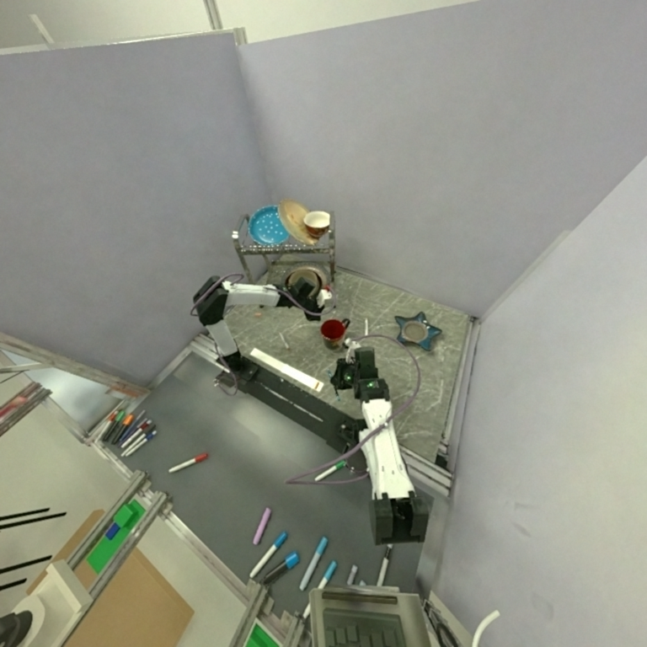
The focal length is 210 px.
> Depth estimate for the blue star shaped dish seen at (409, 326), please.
The camera is 102.2 centimetres from the blue star shaped dish seen at (409, 326).
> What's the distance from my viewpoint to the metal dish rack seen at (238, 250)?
It's about 84.2 centimetres away.
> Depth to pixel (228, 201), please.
It's roughly 94.4 centimetres from the lens.
